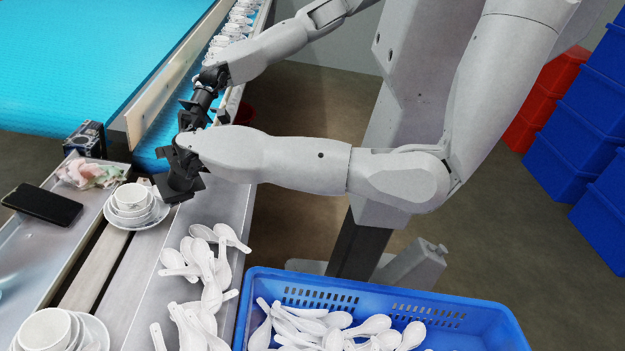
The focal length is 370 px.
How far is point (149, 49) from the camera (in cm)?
183.8
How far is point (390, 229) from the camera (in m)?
1.14
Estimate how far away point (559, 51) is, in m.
0.79
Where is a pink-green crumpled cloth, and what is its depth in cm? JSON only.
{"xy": [113, 176], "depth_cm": 97.3}
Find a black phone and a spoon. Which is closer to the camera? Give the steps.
Black phone: pixel (36, 199), depth ≈ 84.5 cm
Spoon: pixel (183, 269), depth ≈ 73.6 cm
Depths: 73.6 < 84.5
Closer: spoon
